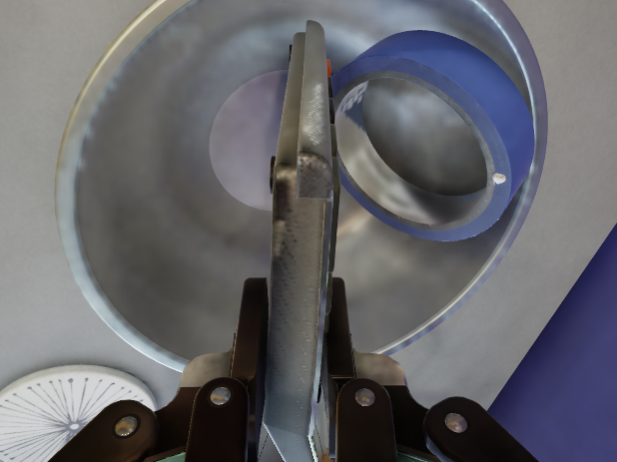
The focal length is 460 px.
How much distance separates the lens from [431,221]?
223mm

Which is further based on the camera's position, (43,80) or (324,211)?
(43,80)

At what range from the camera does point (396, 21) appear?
19.3cm

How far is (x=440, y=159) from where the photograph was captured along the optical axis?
0.242m

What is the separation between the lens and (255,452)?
10.9cm

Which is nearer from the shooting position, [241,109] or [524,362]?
[241,109]

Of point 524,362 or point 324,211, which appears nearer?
point 324,211

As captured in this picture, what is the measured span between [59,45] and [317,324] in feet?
0.556

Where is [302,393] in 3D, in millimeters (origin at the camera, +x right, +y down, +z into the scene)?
(-2, 43, 124)

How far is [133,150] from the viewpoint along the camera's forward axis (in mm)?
196

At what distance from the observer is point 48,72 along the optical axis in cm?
19.7

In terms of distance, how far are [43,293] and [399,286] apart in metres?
0.197

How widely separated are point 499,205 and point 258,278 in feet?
0.353

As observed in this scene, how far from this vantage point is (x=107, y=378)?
0.956 ft

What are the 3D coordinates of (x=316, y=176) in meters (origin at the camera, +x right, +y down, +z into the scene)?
(0.001, -0.010, 0.083)

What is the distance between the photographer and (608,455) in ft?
1.187

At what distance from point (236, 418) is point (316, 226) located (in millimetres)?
44
